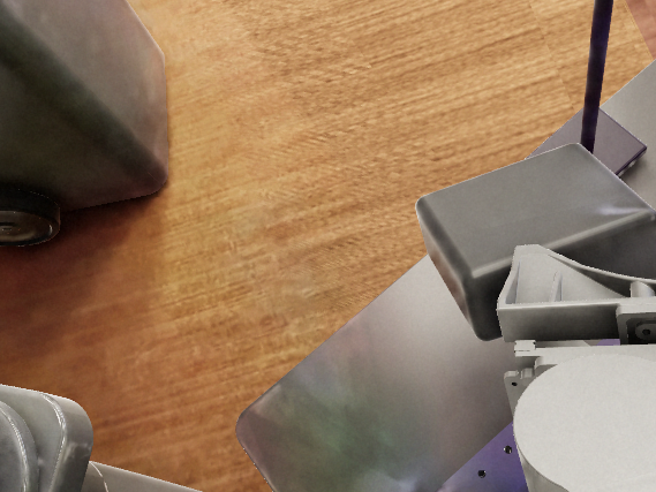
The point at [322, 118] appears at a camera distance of 163 cm.
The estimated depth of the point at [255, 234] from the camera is 159 cm.
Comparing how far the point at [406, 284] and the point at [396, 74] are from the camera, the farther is the point at [396, 74].
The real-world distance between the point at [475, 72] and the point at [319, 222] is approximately 42 cm.
